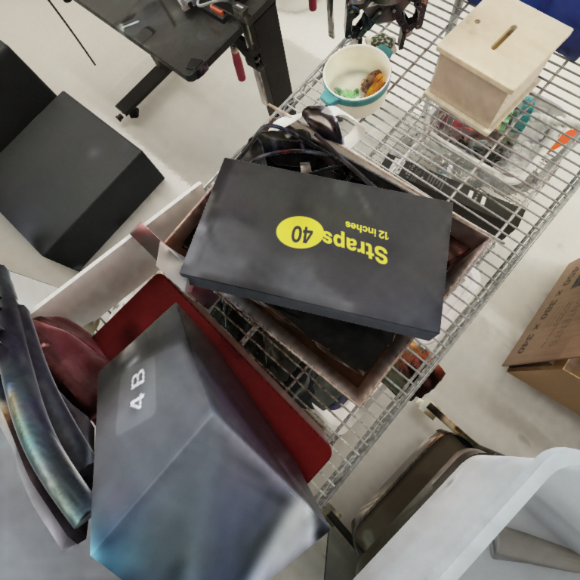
### Tell me the distance from the camera to the black package at [299, 217].
About 40.0 centimeters

### The black cables at [350, 172] vs the wooden box at [483, 70], which is nearer the lens?
The black cables

### Which is at less depth: the dark box at [170, 414] or the surface at [41, 181]?
The dark box at [170, 414]

### Please tell me the depth of the surface at [296, 502] as seen from the camera.
About 34.6 centimeters

### From where this photo was taken, how far away is the surface at [439, 60]?
About 63.6 centimeters

### Range to the surface at [550, 488]?
About 37.5 centimeters

### Estimate how far from the lens the surface at [330, 251] is.
About 38.4 centimeters

